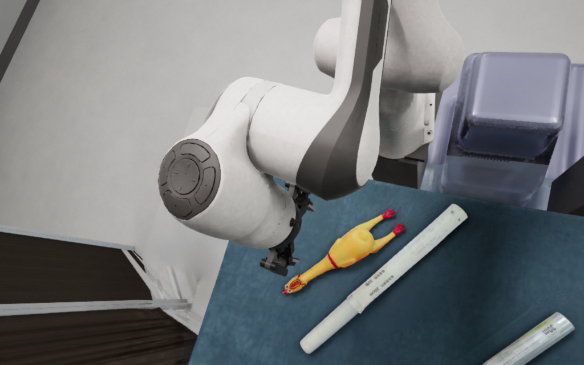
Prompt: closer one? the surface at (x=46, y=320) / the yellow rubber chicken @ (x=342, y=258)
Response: The yellow rubber chicken @ (x=342, y=258)

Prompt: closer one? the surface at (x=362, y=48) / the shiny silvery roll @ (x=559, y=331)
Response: The surface at (x=362, y=48)

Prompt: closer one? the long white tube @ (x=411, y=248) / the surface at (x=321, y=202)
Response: The long white tube @ (x=411, y=248)

